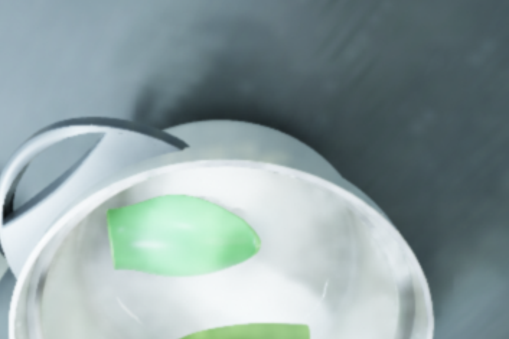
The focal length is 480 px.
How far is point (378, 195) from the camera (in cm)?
17.6
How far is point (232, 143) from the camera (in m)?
0.13
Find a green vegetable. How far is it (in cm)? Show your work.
Location: (180, 234)
Edge pixels: (108, 235), (257, 235)
Size in pixels = 257 − 108 = 149 px
Real size ≈ 5.3 cm
Depth = focal length × real size ÷ size in pixels = 480 × 5.3 ÷ 149 = 17.1 cm
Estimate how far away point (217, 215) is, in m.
0.17
